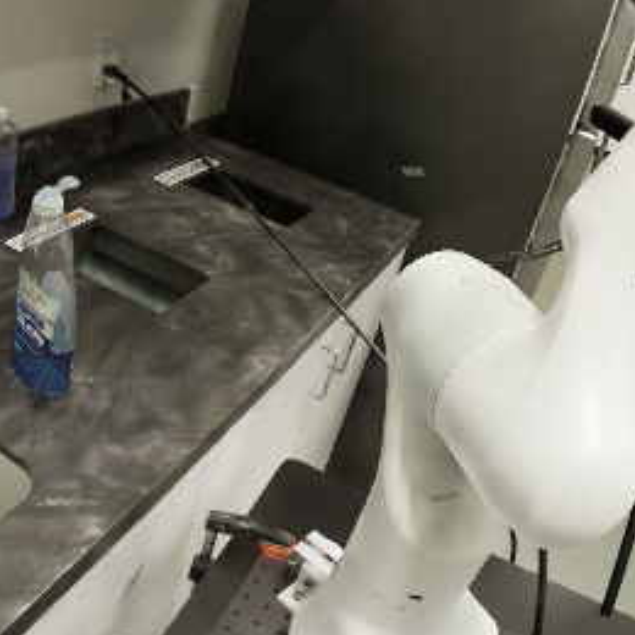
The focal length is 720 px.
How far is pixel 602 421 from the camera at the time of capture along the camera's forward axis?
38.8 cm

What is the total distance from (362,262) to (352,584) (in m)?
0.771

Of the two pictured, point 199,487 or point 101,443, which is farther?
point 199,487

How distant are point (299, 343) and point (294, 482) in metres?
0.195

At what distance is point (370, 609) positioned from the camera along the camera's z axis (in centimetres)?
55.4

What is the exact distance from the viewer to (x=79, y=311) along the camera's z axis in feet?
3.023

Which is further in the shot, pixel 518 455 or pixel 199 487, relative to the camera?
pixel 199 487

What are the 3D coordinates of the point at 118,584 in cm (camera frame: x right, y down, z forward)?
(-22.4, 31.0, 76.2)

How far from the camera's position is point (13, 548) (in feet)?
1.930

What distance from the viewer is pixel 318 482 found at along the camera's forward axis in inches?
37.10

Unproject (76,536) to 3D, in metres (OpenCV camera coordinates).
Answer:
(-0.223, 0.207, 0.623)

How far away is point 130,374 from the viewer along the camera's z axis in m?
0.843

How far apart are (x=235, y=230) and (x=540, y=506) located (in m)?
0.934

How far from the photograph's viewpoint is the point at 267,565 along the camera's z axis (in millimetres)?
787

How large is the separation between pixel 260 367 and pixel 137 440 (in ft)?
0.726

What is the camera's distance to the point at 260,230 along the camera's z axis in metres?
1.266

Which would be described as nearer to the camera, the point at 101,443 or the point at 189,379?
the point at 101,443
